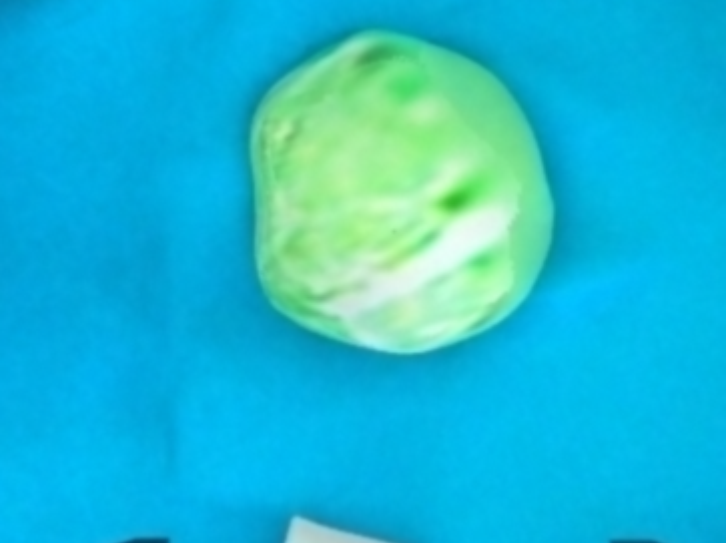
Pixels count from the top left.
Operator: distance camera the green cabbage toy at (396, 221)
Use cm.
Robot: 13.7cm
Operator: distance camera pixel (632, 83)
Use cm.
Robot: 15.9cm
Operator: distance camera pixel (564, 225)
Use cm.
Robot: 16.5cm
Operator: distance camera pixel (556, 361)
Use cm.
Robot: 17.1cm
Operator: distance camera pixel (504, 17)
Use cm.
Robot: 15.7cm
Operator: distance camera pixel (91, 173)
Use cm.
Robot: 17.0cm
